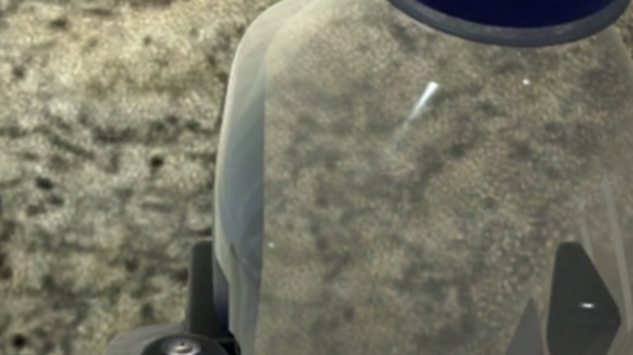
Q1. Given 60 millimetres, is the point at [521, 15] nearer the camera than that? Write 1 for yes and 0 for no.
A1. 0

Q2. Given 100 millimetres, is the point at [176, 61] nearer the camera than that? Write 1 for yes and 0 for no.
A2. 0

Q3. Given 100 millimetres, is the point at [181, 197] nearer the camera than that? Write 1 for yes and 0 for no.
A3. 0

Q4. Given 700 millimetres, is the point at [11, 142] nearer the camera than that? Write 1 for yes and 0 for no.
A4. 1

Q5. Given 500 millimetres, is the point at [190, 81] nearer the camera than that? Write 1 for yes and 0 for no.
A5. 1

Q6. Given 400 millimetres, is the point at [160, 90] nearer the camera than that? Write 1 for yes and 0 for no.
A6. 1

